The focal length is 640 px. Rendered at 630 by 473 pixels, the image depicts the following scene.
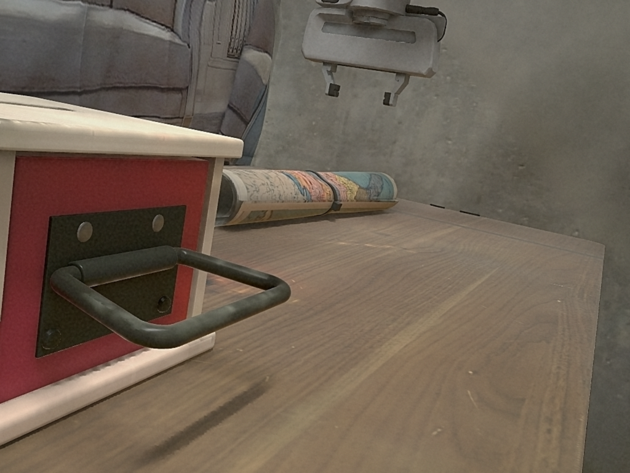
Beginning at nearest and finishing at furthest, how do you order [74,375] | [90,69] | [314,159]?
[74,375]
[90,69]
[314,159]

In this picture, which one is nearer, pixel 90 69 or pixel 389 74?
pixel 90 69

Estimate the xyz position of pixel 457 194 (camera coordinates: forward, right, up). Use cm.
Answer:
(128.1, 28.6, 8.3)

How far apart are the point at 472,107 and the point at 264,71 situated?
1.402 ft

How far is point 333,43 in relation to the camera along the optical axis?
35.95 inches

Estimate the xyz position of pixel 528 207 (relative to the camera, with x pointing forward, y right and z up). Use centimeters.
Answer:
(122.5, 41.0, 5.5)

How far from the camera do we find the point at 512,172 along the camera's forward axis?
4.038 ft

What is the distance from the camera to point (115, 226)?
25.8 centimetres

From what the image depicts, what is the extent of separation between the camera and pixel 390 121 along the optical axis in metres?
1.32

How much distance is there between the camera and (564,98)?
117.8 centimetres

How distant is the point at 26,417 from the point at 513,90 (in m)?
1.15

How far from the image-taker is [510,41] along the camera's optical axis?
1208 millimetres

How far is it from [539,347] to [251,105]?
0.98 meters

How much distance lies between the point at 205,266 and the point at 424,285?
0.32 m

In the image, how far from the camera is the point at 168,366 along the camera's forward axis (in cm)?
30.2

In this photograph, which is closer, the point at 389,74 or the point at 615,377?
the point at 615,377

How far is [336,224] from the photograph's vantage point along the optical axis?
83.2 cm

